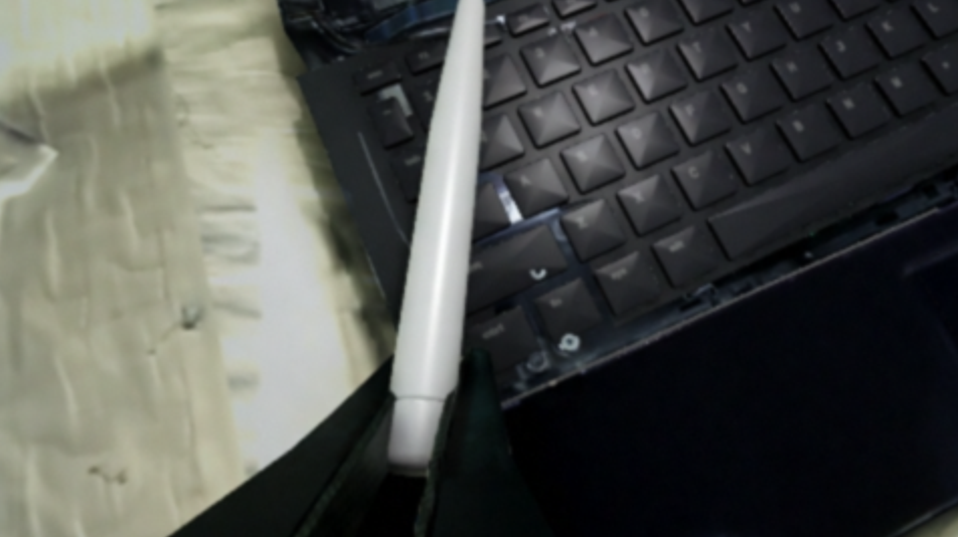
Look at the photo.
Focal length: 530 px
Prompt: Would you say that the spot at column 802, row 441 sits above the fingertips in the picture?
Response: no

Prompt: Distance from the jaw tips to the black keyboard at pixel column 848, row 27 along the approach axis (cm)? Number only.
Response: 13

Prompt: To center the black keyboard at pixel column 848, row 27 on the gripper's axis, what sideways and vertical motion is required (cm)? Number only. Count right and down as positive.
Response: [+13, -4]

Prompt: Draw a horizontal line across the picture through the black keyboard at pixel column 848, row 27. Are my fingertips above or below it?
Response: below

